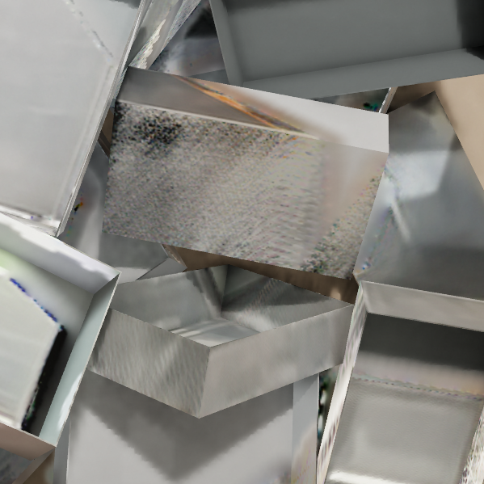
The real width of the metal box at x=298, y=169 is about 14 cm.
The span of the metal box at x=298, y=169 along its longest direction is 20 cm.
